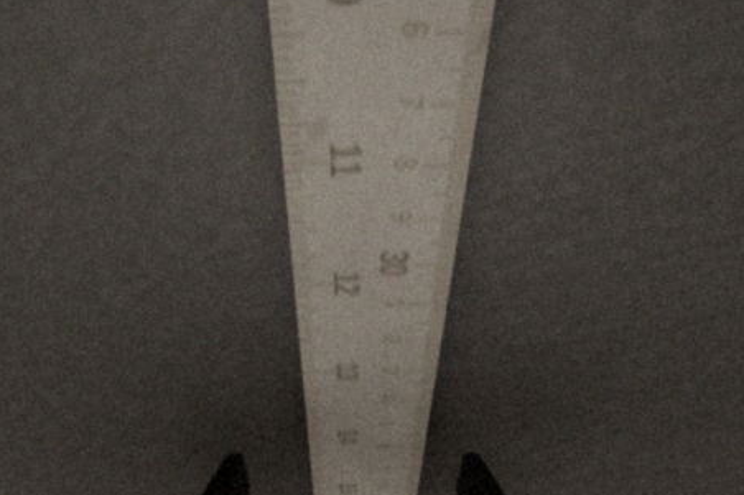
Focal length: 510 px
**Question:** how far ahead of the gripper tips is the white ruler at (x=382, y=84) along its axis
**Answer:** 11 mm

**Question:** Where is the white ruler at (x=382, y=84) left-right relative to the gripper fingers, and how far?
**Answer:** right by 4 mm

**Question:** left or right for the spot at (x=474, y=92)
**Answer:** right

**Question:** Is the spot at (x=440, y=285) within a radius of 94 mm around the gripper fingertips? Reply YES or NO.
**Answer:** YES

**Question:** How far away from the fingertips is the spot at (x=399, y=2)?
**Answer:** 93 mm

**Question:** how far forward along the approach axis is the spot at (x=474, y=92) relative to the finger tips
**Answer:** 11 mm

